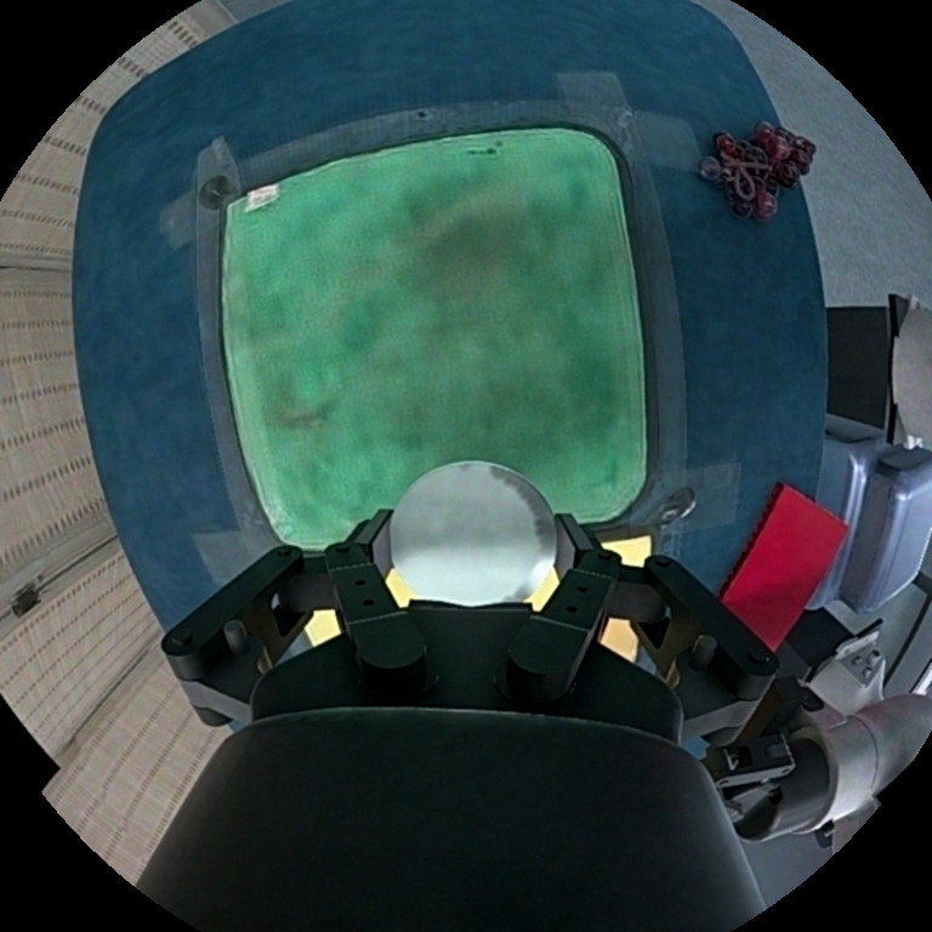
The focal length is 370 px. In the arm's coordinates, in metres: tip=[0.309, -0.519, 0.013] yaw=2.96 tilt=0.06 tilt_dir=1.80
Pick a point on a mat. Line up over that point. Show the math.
Mat: at (657, 347)
Where the gripper would land: (474, 472)
Offset right in the image ≈ 0.118 m
Offset up in the image ≈ 0.087 m
Image right, in the arm's axes = (cos(yaw), sin(yaw)) = (cos(2.96), sin(2.96)) = (-0.984, 0.181)
Image up, in the arm's axes = (-sin(yaw), cos(yaw)) = (-0.181, -0.984)
Move = offset right * image right + offset up * image up = 0.118 * (-0.984, 0.181) + 0.087 * (-0.181, -0.984) = (-0.132, -0.064) m
New position = tip + move = (0.309, -0.519) + (-0.132, -0.064) = (0.177, -0.583) m
Distance to move = sqrt((-0.132)^2 + (-0.064)^2) = 0.147 m
Lined up to begin with (within 0.02 m)? 0.147 >= 0.02, so no
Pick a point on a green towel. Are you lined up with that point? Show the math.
Green towel: at (379, 336)
Where the gripper would land: (474, 472)
Offset right in the image ≈ -0.059 m
Offset up in the image ≈ 0.086 m
Image right, in the arm's axes = (cos(yaw), sin(yaw)) = (cos(2.96), sin(2.96)) = (-0.984, 0.181)
Image up, in the arm's axes = (-sin(yaw), cos(yaw)) = (-0.181, -0.984)
Move = offset right * image right + offset up * image up = -0.059 * (-0.984, 0.181) + 0.086 * (-0.181, -0.984) = (0.042, -0.095) m
New position = tip + move = (0.309, -0.519) + (0.042, -0.095) = (0.351, -0.614) m
Distance to move = sqrt(0.042^2 + (-0.095)^2) = 0.104 m
Lined up (within 0.02 m)? 0.104 >= 0.02, so no
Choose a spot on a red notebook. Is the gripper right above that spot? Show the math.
Red notebook: at (793, 563)
Where the gripper would land: (474, 472)
Offset right in the image ≈ 0.312 m
Offset up in the image ≈ -0.087 m
Image right, in the arm's axes = (cos(yaw), sin(yaw)) = (cos(2.96), sin(2.96)) = (-0.984, 0.181)
Image up, in the arm's axes = (-sin(yaw), cos(yaw)) = (-0.181, -0.984)
Move = offset right * image right + offset up * image up = 0.312 * (-0.984, 0.181) + (-0.087) * (-0.181, -0.984) = (-0.291, 0.142) m
New position = tip + move = (0.309, -0.519) + (-0.291, 0.142) = (0.018, -0.377) m
Distance to move = sqrt((-0.291)^2 + 0.142^2) = 0.324 m
Lined up (within 0.02 m)? 0.324 >= 0.02, so no
